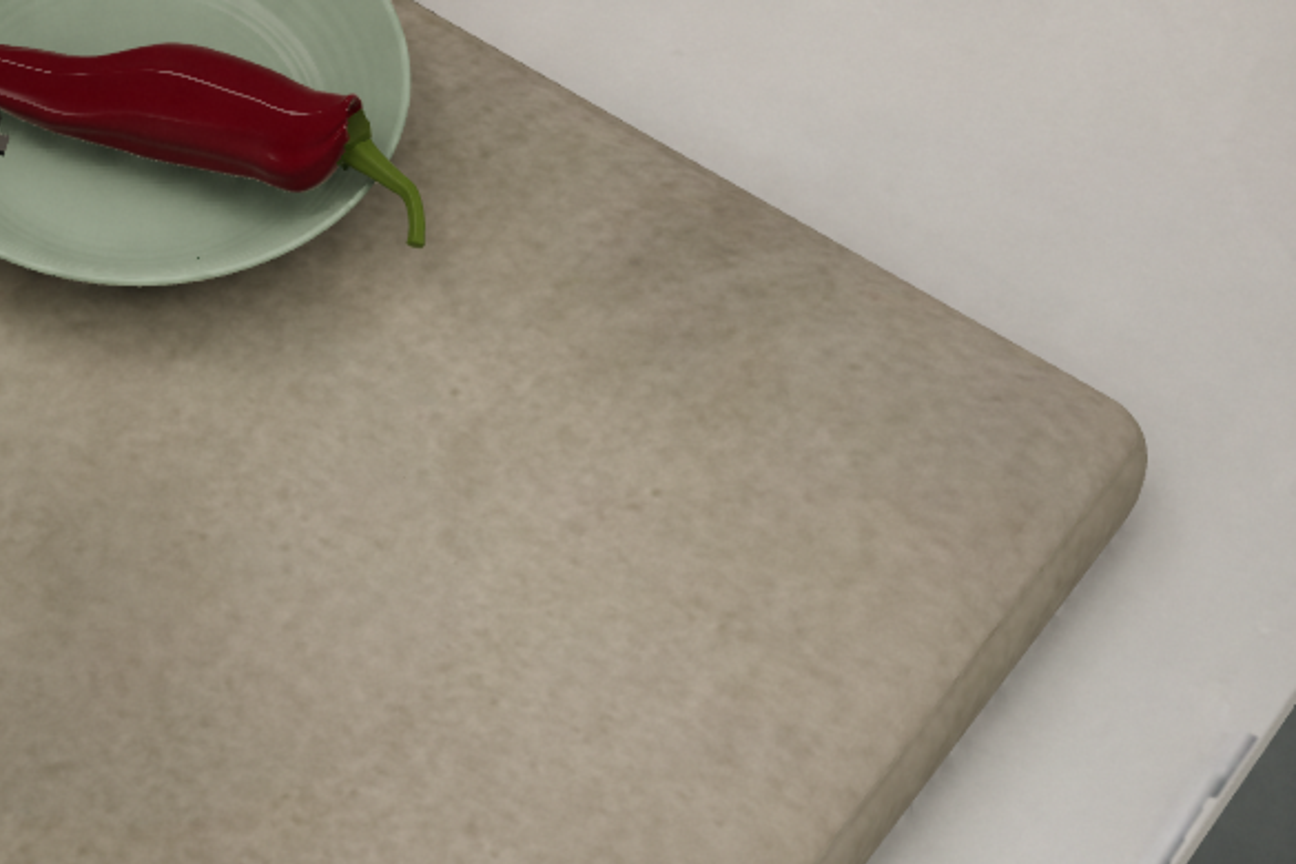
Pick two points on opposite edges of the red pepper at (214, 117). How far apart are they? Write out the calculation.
Physical size ~ 4.1 cm
Endpoints: (198, 168), (234, 55)
Apparent size = sqrt((234 - 198)**2 + (168 - 55)**2) = 119 px
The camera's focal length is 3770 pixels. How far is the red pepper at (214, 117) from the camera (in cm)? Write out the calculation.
Distance from the camera = focal length * physical size / apparent size = 3770 * 4.1 / 119 = 129.9 cm
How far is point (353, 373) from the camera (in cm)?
129.3
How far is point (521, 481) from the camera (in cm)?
127.1
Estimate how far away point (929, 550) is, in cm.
126.7
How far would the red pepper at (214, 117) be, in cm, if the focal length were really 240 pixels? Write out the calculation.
Distance from the camera = focal length * physical size / apparent size = 240 * 4.1 / 119 = 8.3 cm
